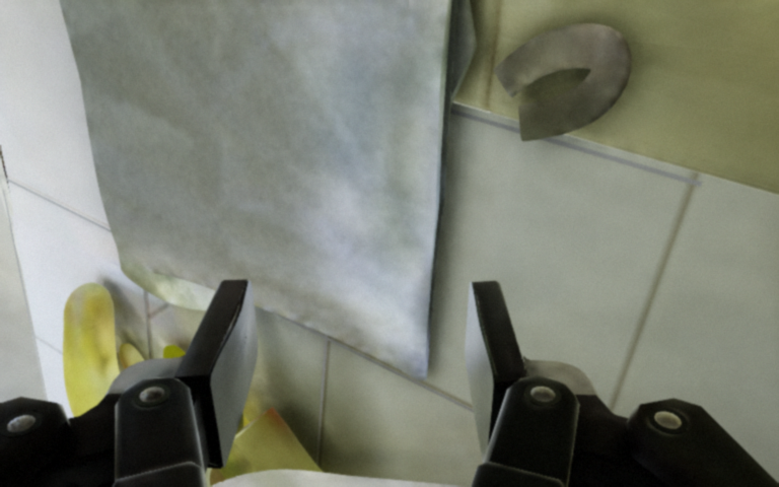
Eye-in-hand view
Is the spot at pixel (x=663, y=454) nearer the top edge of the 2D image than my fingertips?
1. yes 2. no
2. no
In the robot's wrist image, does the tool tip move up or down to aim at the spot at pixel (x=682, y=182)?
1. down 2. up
2. up
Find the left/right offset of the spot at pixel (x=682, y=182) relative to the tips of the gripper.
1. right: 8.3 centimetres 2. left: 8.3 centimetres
1. right: 8.3 centimetres
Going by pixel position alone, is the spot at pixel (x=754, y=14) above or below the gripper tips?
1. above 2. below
1. above
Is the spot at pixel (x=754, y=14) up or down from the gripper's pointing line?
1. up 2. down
1. up
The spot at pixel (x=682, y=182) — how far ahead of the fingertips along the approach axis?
2.9 centimetres.
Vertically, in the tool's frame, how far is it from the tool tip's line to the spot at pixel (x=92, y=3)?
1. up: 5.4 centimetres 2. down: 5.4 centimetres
1. up: 5.4 centimetres
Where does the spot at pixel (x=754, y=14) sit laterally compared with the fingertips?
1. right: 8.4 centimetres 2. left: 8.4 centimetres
1. right: 8.4 centimetres
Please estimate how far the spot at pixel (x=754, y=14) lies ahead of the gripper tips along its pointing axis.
1.5 centimetres.
